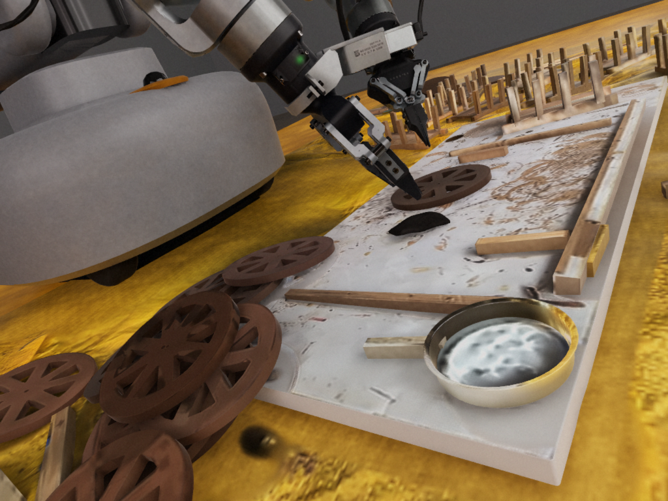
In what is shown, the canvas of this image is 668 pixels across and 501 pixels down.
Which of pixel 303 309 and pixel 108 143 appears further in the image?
pixel 108 143

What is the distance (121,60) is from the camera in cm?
75.4

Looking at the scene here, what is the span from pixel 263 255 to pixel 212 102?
31.3 cm

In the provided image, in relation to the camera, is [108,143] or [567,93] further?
[567,93]

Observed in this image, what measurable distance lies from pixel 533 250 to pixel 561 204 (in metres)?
0.093

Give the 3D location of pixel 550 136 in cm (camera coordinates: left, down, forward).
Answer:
(-30.1, -15.8, 62.6)

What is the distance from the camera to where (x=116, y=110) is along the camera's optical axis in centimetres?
61.6

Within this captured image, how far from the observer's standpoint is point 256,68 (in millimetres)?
385

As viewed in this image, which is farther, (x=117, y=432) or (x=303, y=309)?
(x=303, y=309)

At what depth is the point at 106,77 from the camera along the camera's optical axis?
73.1 centimetres

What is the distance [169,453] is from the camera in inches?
10.57

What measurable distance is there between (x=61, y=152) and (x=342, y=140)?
0.402 metres

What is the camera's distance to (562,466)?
0.205 m

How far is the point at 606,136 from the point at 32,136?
2.372ft

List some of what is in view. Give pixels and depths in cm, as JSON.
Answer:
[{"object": "dark brown curved block", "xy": [439, 218], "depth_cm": 47.9}, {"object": "long stick", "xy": [575, 249], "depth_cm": 31.4}, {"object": "wheel", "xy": [227, 399], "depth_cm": 29.3}, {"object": "thin stick", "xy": [432, 305], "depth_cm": 32.9}]

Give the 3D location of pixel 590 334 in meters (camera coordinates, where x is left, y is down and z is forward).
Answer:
(-0.146, 0.048, 0.256)

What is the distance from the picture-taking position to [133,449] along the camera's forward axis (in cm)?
28.8

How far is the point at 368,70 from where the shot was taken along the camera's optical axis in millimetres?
647
